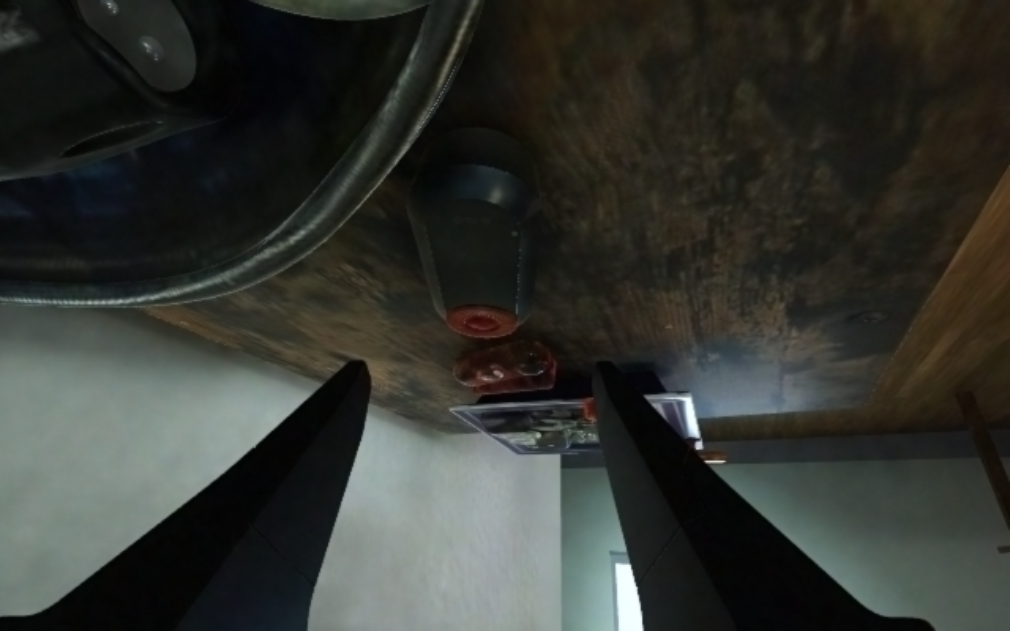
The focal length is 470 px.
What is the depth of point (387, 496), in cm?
39.0
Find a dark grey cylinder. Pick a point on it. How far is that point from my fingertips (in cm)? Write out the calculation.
Where the fingertips would meet: pixel (481, 367), depth ≈ 12.9 cm
Dark grey cylinder: pixel (467, 174), depth ≈ 11.8 cm
Forward = object depth − fingertip depth = 11.8 − 12.9 = -1.1 cm
Right of the fingertips ≈ -0.3 cm
Down from the fingertips ≈ -5.0 cm
Total distance = √(forward² + right² + down²) = √((-1.1)² + (-0.3)² + (-5.0)²) = 5.1 cm
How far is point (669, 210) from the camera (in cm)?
15.7
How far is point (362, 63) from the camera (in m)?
0.083
